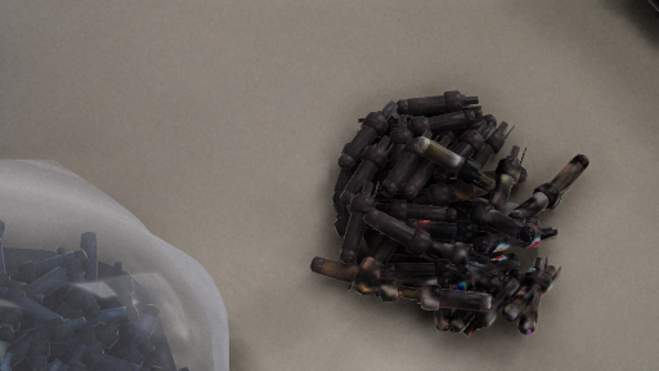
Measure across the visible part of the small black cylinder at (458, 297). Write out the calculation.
Actual span ≈ 1.9 cm
Endpoints: (404, 295), (492, 299)
Span in the image = sqrt((492 - 404)^2 + (299 - 295)^2) = 88 px
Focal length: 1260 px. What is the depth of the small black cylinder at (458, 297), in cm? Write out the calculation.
Depth = focal length * actual span / span in the image = 1260 * 1.9 / 88 = 27.2 cm
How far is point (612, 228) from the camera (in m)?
0.29
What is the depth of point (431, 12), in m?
0.31
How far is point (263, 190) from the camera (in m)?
0.29
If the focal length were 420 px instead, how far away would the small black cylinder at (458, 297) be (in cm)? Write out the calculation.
Depth = focal length * actual span / span in the image = 420 * 1.9 / 88 = 9.1 cm
